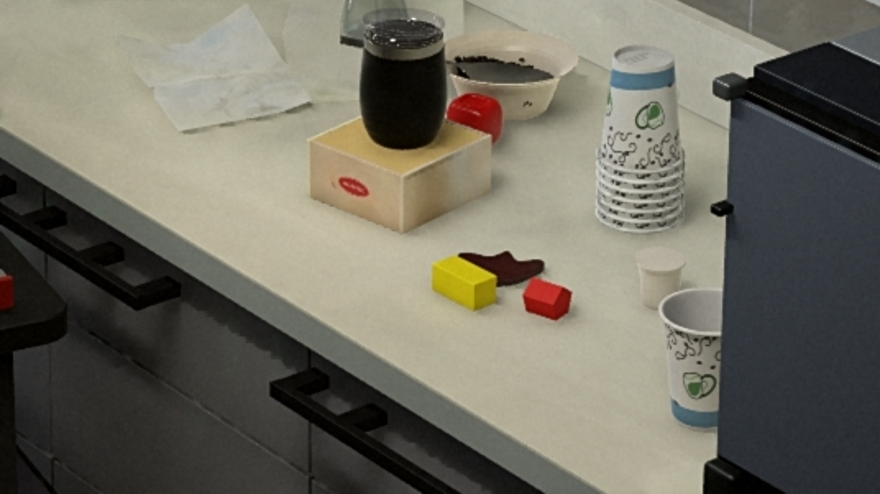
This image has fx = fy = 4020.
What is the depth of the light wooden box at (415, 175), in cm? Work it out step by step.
True size ~ 18.2 cm
Edge pixels: (307, 174), (490, 177)
Size in pixels = sqrt((490 - 307)**2 + (177 - 174)**2) = 183 px
Depth = focal length * true size / size in pixels = 4020 * 18.2 / 183 = 399.8 cm
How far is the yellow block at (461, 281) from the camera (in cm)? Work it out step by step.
True size ~ 6.8 cm
Edge pixels: (432, 267), (495, 298)
Size in pixels = sqrt((495 - 432)**2 + (298 - 267)**2) = 70 px
Depth = focal length * true size / size in pixels = 4020 * 6.8 / 70 = 390.5 cm
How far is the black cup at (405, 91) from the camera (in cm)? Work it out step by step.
True size ~ 8.6 cm
Edge pixels: (359, 91), (448, 91)
Size in pixels = 448 - 359 = 89 px
Depth = focal length * true size / size in pixels = 4020 * 8.6 / 89 = 388.4 cm
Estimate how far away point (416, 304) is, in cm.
376.3
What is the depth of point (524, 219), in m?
3.940
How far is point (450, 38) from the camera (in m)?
4.352
